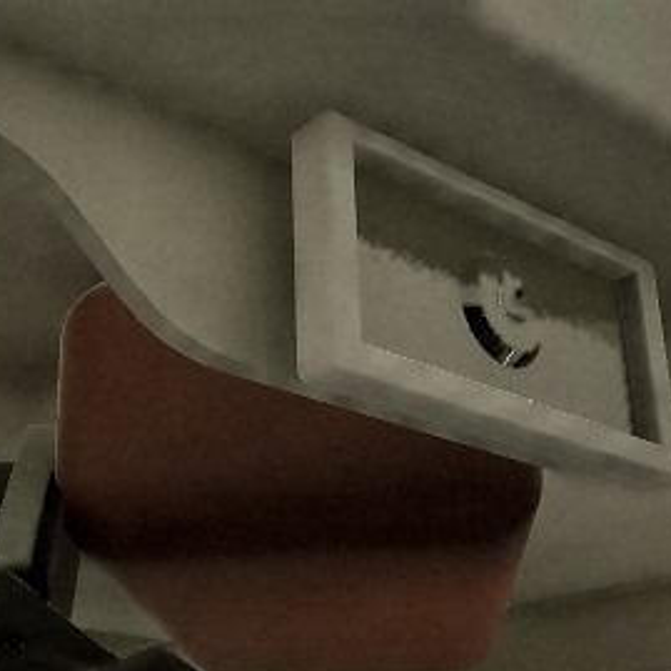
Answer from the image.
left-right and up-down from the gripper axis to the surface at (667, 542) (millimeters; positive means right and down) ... (78, 57)
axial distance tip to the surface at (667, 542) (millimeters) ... 74
